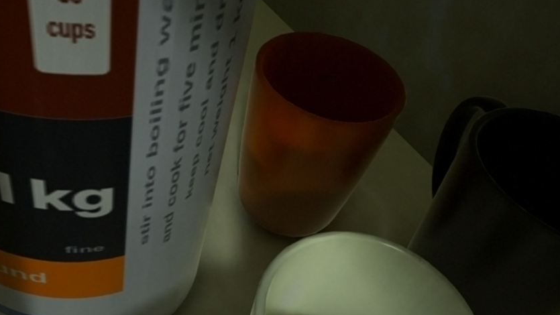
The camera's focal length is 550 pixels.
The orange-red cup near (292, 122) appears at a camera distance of 10 inches.
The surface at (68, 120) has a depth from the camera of 6 inches.
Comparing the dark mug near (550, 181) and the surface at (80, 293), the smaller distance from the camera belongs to the surface at (80, 293).
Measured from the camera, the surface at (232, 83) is 8 inches away.
